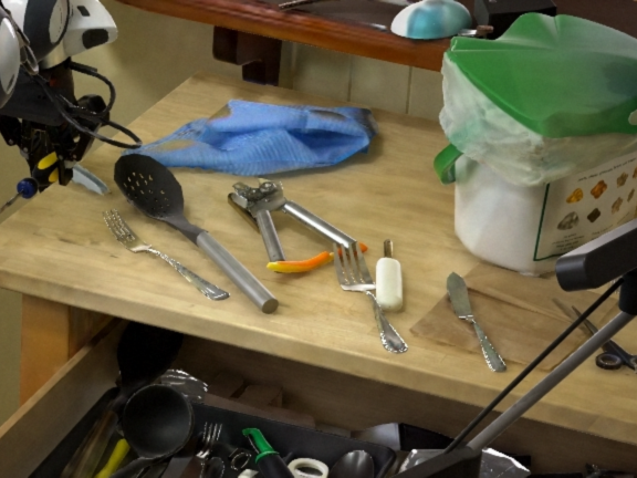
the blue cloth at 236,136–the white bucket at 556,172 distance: 0.5 m
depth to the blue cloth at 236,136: 3.2 m
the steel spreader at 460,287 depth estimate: 2.8 m
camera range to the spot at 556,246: 2.9 m
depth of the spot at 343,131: 3.2 m
